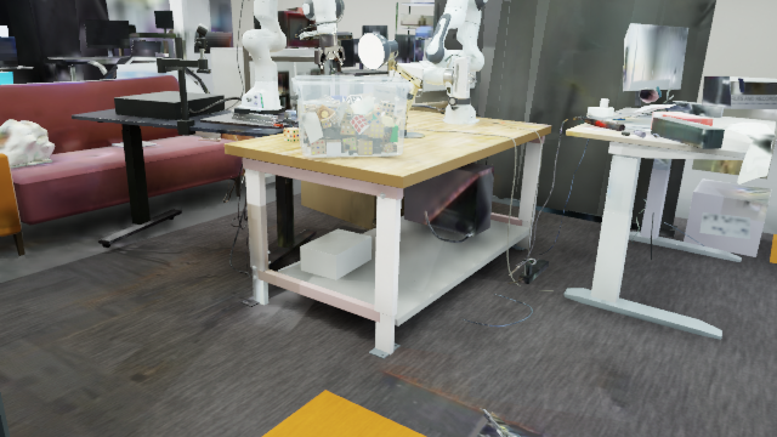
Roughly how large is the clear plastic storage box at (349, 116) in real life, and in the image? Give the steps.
Actual span ≈ 40.9 cm
Opposite edges: (298, 116), (405, 116)
Span in the image = 405 - 298 = 107 px
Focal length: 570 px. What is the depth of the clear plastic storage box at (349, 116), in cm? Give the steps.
Depth = focal length × actual span / span in the image = 570 × 40.9 / 107 = 217.9 cm
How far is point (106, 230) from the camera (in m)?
3.52
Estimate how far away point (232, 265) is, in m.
3.03
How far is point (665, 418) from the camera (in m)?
1.89
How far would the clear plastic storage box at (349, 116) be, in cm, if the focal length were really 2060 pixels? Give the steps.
Depth = focal length × actual span / span in the image = 2060 × 40.9 / 107 = 787.4 cm
